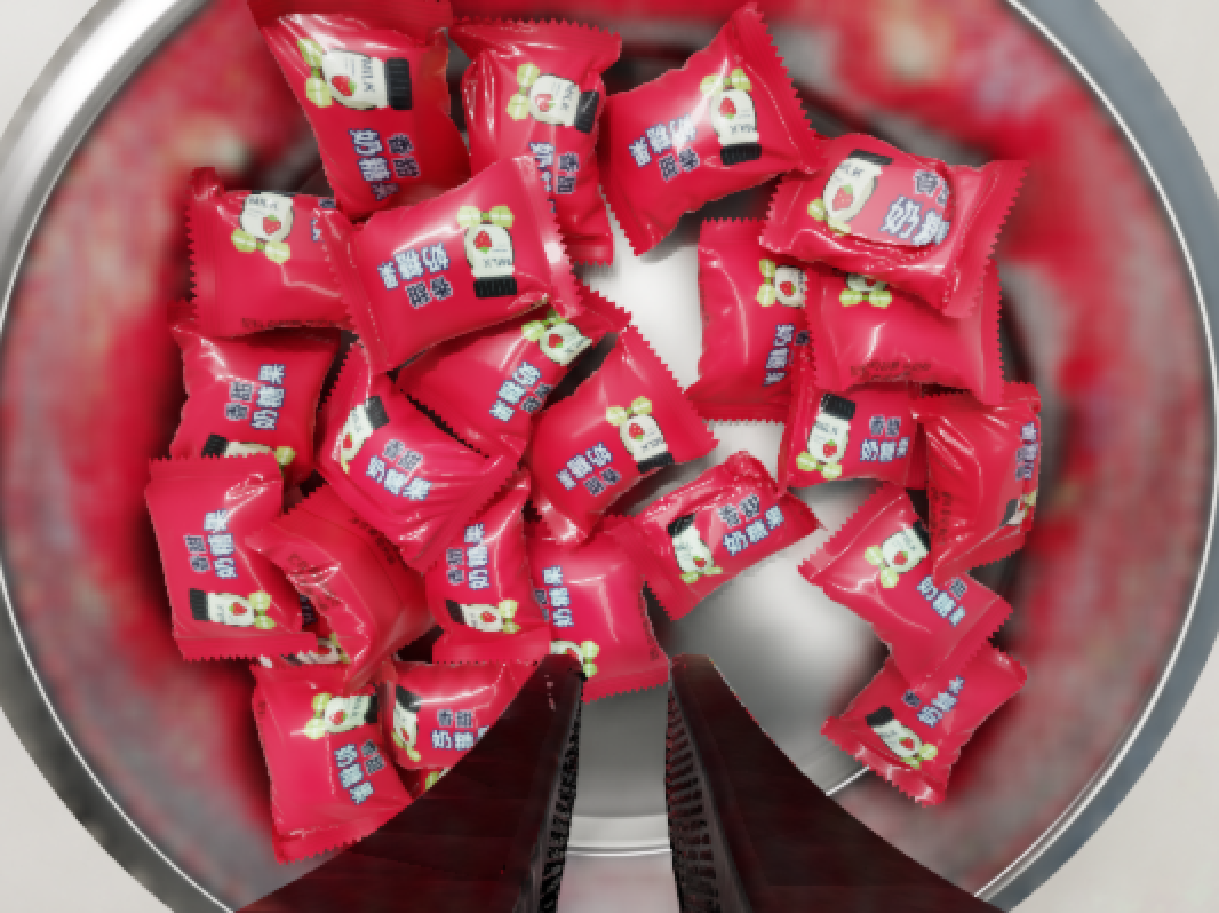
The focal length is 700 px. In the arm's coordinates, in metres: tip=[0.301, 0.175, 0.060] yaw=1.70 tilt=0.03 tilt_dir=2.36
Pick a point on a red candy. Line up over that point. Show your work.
Red candy: pixel (870, 191)
Where the gripper would land: (621, 610)
Gap right in the picture: about 0.043 m
Gap up in the picture: about 0.087 m
Picture right, in the arm's axes = (cos(yaw), sin(yaw)) = (cos(1.70), sin(1.70)) = (-0.129, 0.992)
Picture up, in the arm's axes = (-sin(yaw), cos(yaw)) = (-0.992, -0.129)
Move = gap right * picture right + gap up * picture up = 0.043 * (-0.129, 0.992) + 0.087 * (-0.992, -0.129) = (-0.092, 0.031) m
Goal = tip + move = (0.301, 0.175) + (-0.092, 0.031) = (0.209, 0.206) m
Distance to move = sqrt((-0.092)^2 + 0.031^2) = 0.097 m
Already lined up (within 0.02 m)? 0.097 >= 0.02, so no
